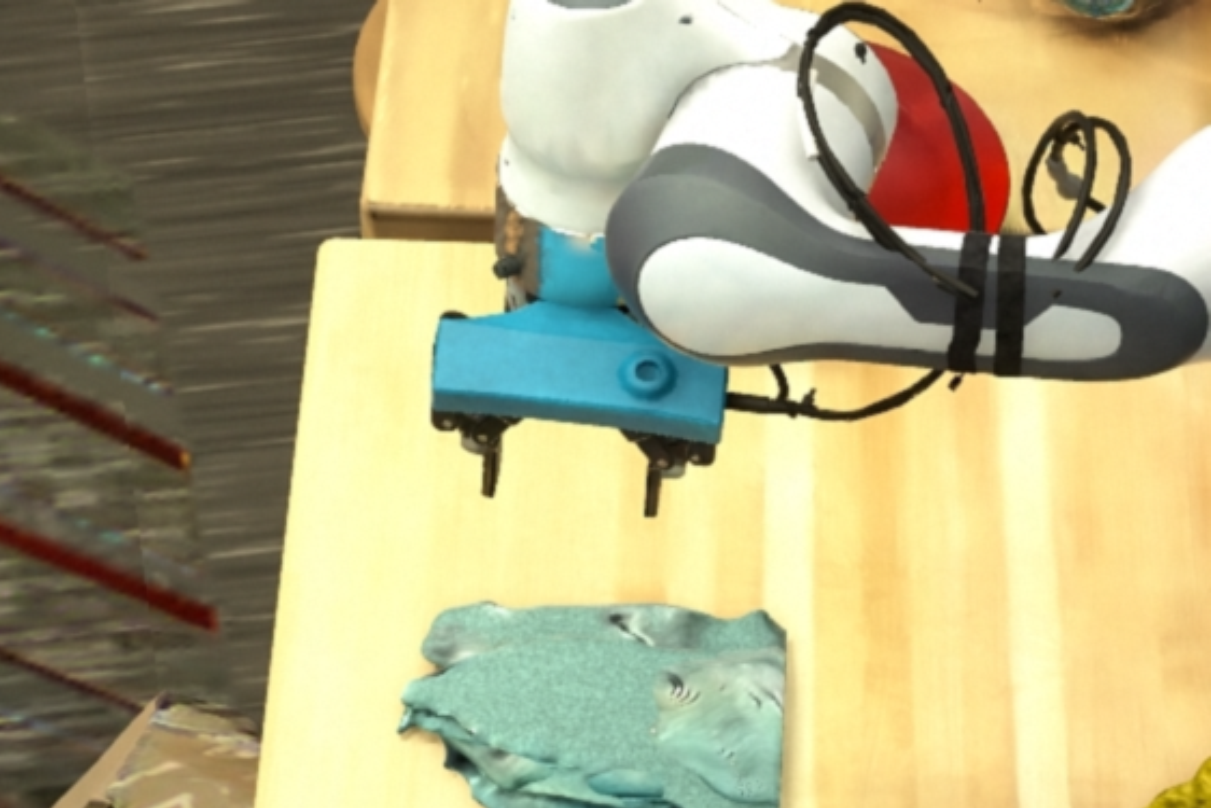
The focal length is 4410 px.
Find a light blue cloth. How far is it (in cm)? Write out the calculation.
Position in the image: (567, 772)
Opposite edges: (401, 722), (782, 736)
Size in pixels = sqrt((782 - 401)^2 + (736 - 722)^2) = 381 px
Actual size: about 20.0 cm
Depth = focal length * actual size / size in pixels = 4410 * 20.0 / 381 = 231.5 cm
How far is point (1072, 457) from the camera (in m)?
2.459
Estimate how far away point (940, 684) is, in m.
2.341
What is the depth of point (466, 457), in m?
2.460
